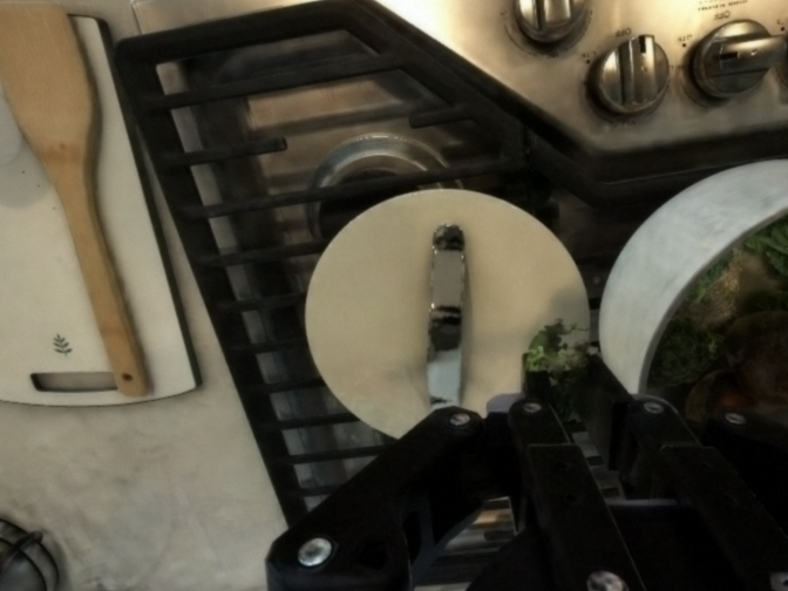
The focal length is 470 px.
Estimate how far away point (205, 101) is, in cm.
29.4
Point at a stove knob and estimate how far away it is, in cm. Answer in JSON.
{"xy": [731, 60], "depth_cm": 27.2}
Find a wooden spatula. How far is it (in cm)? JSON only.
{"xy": [25, 67], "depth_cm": 31.8}
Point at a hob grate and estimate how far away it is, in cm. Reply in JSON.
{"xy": [393, 47], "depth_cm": 28.0}
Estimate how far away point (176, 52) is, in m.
0.284
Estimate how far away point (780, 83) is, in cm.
30.9
